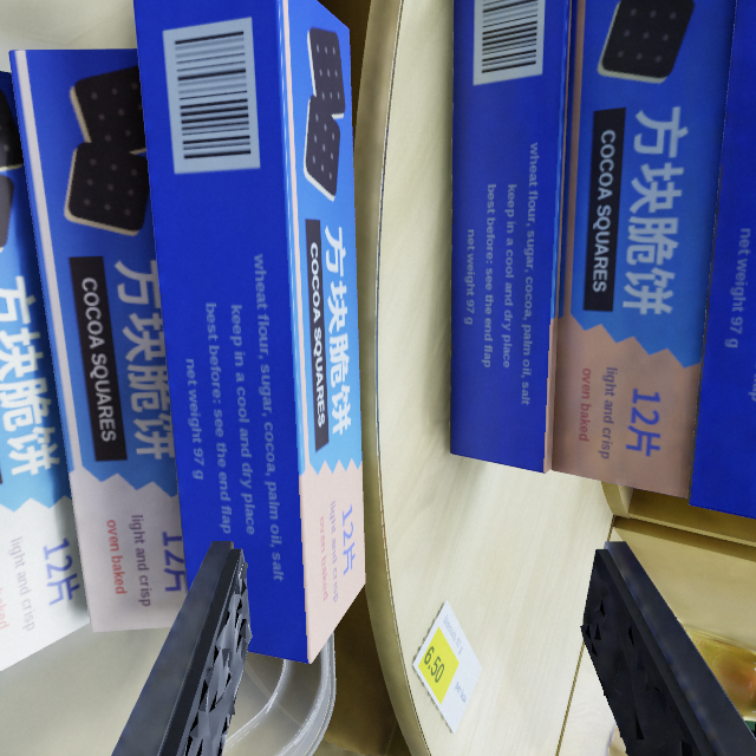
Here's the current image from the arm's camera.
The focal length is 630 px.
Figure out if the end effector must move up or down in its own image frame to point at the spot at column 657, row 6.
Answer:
Up.
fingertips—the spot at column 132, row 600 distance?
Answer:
163 mm.
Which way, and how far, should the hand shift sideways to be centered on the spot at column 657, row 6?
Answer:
87 mm right.
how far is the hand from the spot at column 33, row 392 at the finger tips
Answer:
174 mm.
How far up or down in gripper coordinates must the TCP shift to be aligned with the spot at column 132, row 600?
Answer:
86 mm down.
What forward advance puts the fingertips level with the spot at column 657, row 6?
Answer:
147 mm.
